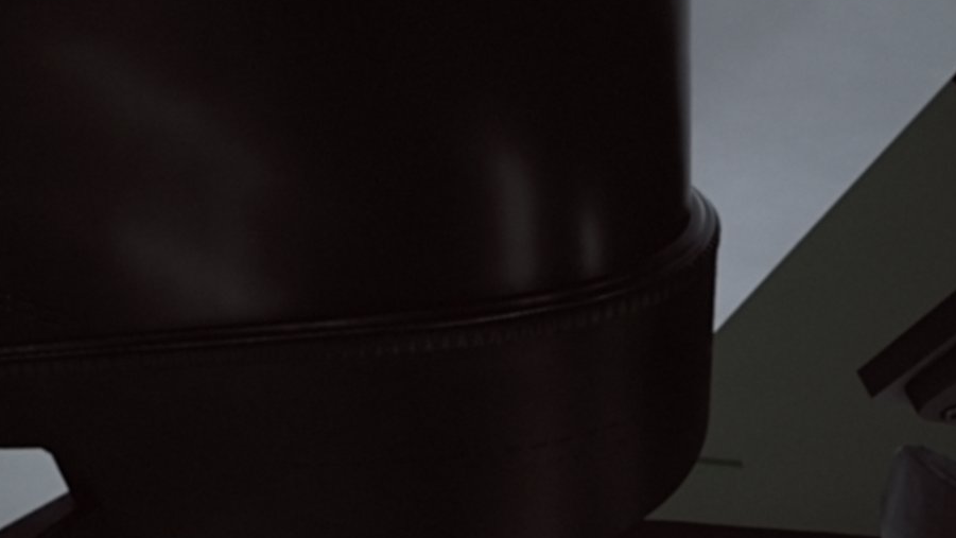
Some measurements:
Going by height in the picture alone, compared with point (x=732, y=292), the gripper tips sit lower.
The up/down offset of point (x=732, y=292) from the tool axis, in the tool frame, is 4.2 cm down.
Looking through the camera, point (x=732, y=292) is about 23.3 cm away.
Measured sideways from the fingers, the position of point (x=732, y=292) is 7.5 cm to the right.
